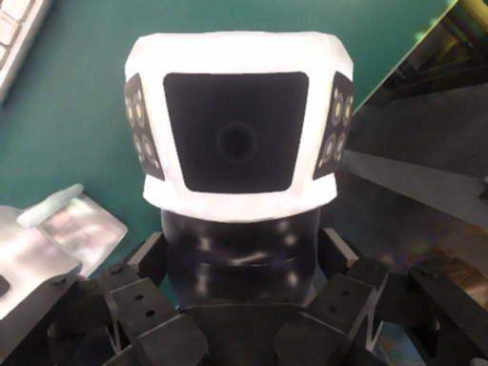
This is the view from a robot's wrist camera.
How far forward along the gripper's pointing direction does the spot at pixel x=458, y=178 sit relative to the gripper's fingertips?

13.5 cm

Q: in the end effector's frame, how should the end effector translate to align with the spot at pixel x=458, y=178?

24.0 cm to the right and 1.2 cm up

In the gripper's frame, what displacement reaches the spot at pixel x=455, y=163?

24.0 cm to the right, 2.8 cm up and 14.4 cm forward

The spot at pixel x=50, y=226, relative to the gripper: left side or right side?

left

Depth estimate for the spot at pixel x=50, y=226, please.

19.5 cm

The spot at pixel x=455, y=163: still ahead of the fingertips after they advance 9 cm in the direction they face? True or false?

true

